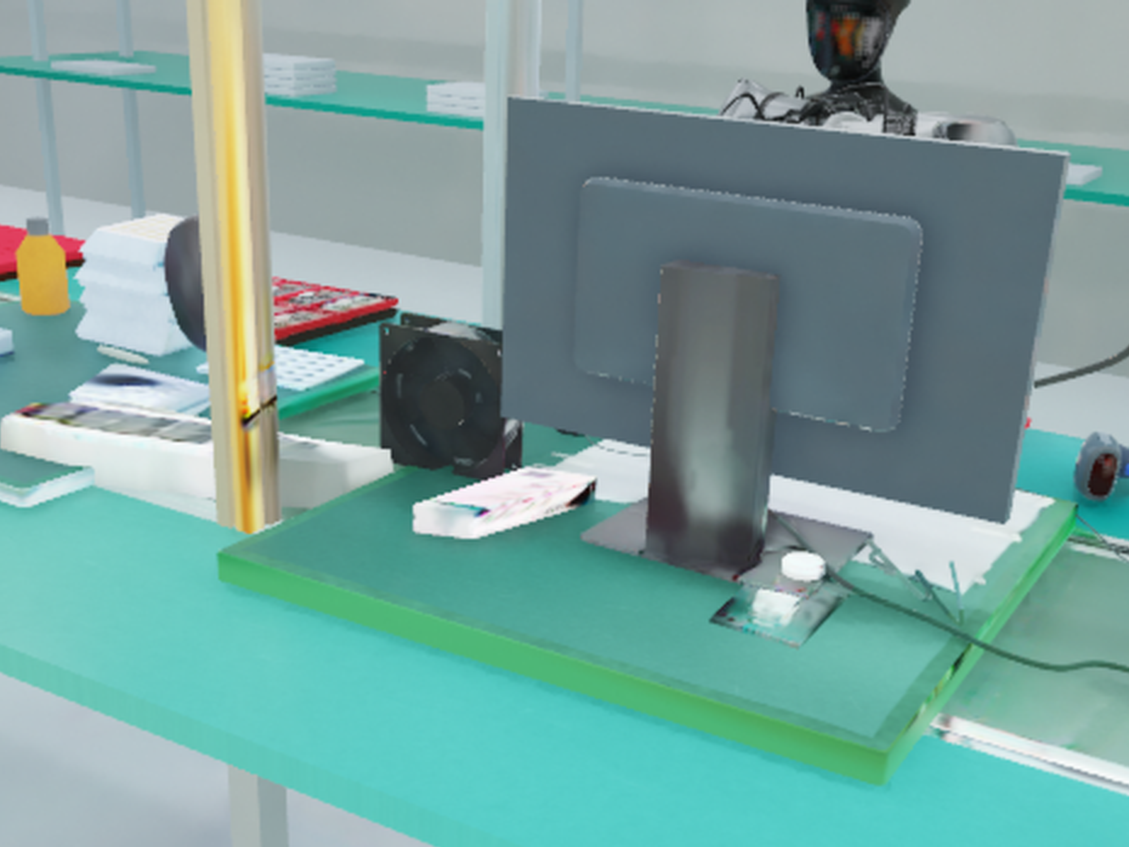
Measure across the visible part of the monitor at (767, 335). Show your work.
Actual span ≈ 37.5 cm
Endpoints: (742, 584), (789, 124)
Apparent span = sqrt((789 - 742)^2 + (584 - 124)^2) = 462 px
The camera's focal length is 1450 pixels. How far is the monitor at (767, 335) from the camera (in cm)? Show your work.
Distance from the camera = focal length * actual span / apparent span = 1450 * 37.5 / 462 = 117.7 cm
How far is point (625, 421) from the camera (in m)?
1.301
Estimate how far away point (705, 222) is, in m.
1.170
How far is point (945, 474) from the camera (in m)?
1.160
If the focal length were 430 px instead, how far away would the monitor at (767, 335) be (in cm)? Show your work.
Distance from the camera = focal length * actual span / apparent span = 430 * 37.5 / 462 = 34.9 cm
